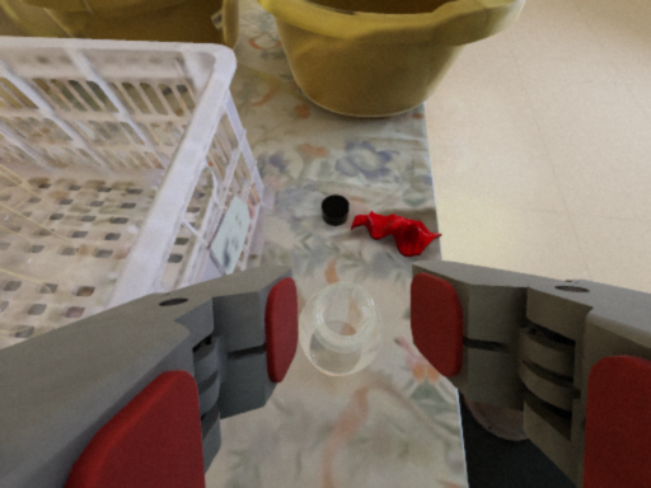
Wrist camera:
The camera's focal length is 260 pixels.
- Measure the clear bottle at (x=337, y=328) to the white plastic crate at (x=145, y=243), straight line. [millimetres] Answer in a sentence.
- The straight-line distance between the clear bottle at (x=337, y=328) and the white plastic crate at (x=145, y=243) is 200 mm.
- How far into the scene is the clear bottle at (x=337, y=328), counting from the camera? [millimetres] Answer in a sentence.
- The depth at the clear bottle at (x=337, y=328) is 282 mm.
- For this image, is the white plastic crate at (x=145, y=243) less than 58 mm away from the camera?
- no
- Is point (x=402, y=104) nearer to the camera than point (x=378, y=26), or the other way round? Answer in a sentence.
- Checking point (x=378, y=26) against point (x=402, y=104), the one with less depth is point (x=378, y=26).
